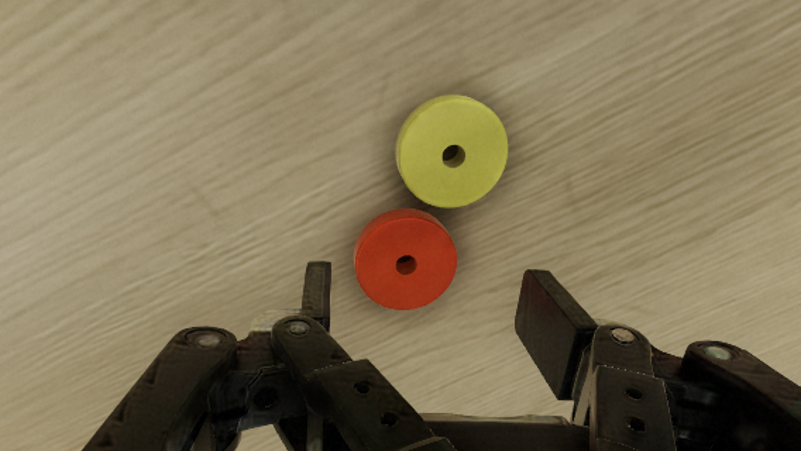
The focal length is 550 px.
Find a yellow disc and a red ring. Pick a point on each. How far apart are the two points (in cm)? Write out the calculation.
Yellow disc: at (470, 178), depth ≈ 18.0 cm
Red ring: at (437, 245), depth ≈ 18.9 cm
Difference in the image plane ≈ 2.4 cm
Depth difference = 18.9 − 18.0 = 0.9 cm
Total distance = √(difference in the image plane² + depth difference²) = √(2.4² + 0.9²) = 2.6 cm
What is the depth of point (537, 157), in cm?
18.9
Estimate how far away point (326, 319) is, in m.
0.13
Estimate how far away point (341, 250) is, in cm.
20.0
